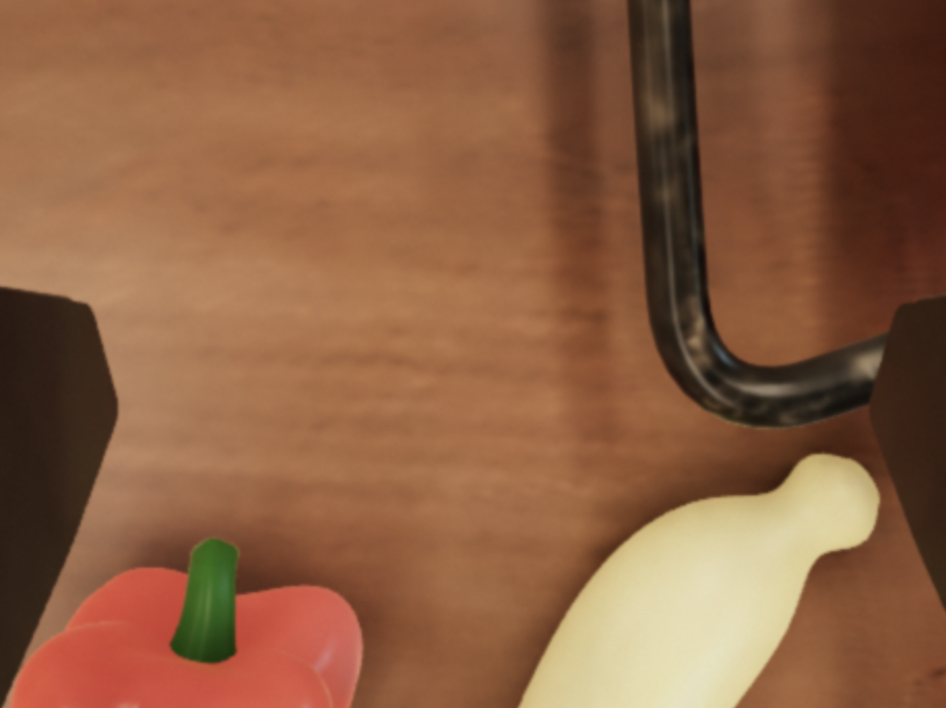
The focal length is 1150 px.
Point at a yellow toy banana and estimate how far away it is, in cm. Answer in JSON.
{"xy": [717, 564], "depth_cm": 16.7}
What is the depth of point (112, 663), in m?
0.15
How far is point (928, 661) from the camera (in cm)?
19.2
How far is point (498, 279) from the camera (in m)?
0.19
